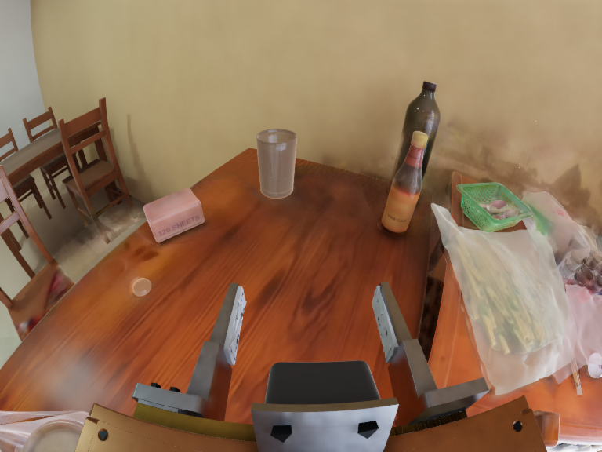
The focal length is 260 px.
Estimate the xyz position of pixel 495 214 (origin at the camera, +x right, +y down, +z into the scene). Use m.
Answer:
(0.458, -0.027, 0.500)

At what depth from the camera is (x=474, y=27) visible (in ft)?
1.45

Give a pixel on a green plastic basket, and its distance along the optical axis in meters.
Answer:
(486,226), 0.475 meters

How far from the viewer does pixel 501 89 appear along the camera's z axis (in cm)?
50.1

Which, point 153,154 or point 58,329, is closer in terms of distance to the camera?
point 58,329

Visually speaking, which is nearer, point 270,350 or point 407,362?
point 407,362

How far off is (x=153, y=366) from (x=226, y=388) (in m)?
0.35

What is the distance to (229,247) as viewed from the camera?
0.55 m

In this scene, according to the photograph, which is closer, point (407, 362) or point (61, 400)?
point (407, 362)

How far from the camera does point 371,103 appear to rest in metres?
0.72

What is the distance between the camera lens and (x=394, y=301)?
0.12 metres

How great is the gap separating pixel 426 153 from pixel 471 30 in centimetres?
38.2

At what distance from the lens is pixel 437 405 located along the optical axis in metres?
0.07

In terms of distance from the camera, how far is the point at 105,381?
0.29m

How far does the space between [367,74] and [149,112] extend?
1.23m

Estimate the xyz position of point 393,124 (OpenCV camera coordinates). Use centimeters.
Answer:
(28.4, -31.0, 72.9)

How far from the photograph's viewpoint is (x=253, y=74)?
33.23 inches

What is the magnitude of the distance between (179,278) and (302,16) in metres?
0.81

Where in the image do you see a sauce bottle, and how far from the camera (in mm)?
(406, 198), 531 mm
